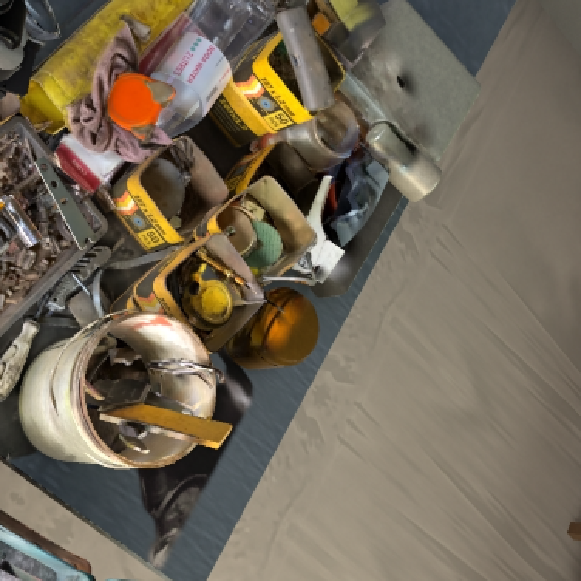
Of the surface at (99, 142) and the surface at (285, 513), the one farther from the camera is the surface at (285, 513).
Depth-wise, the surface at (349, 473) exceeds the surface at (79, 198) by 1.51 meters.
The direct distance between the surface at (45, 450) and the surface at (170, 238) works out to 0.36 meters.
From where the picture was taken, the surface at (45, 450) is about 1.33 meters away.
The estimated depth of the surface at (13, 96) from the camera is 1.29 meters.
Measured from the camera, the surface at (170, 238) is 1.43 meters away.
The surface at (79, 198) and the surface at (13, 96) are 0.19 meters apart.
